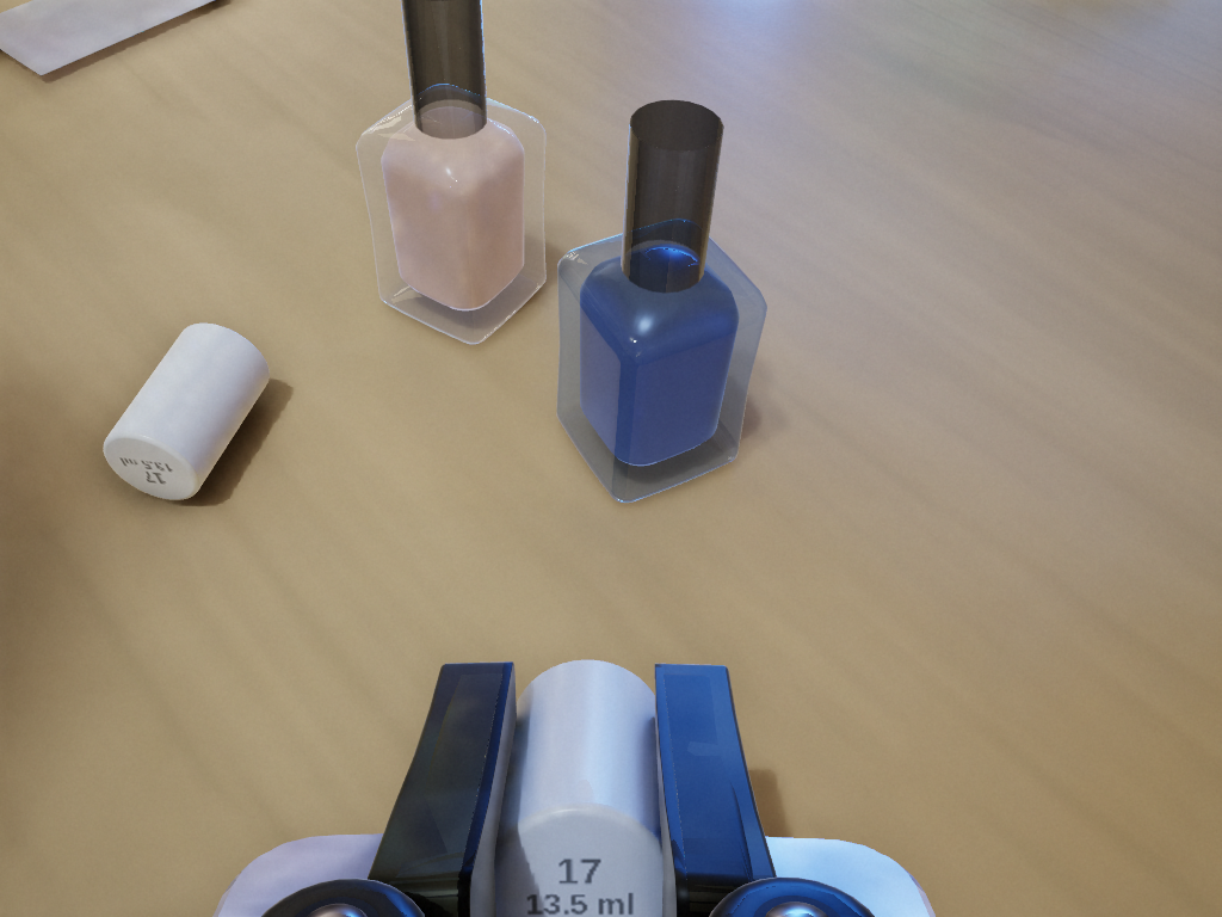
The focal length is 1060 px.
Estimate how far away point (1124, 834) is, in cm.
15.2
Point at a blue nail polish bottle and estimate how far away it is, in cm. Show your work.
Pixel: (684, 315)
Edges: (558, 300), (766, 302)
Apparent size = √((766 - 558)² + (302 - 300)²) = 208 px
Actual size ≈ 3.4 cm
Depth = focal length · actual size / apparent size = 1060 · 3.4 / 208 = 17.3 cm
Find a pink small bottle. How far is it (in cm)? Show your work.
Pixel: (420, 158)
Edges: (360, 172), (544, 171)
Apparent size = √((544 - 360)² + (172 - 171)²) = 184 px
Actual size ≈ 3.4 cm
Depth = focal length · actual size / apparent size = 1060 · 3.4 / 184 = 19.6 cm
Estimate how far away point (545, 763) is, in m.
0.10
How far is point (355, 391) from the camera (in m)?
0.20
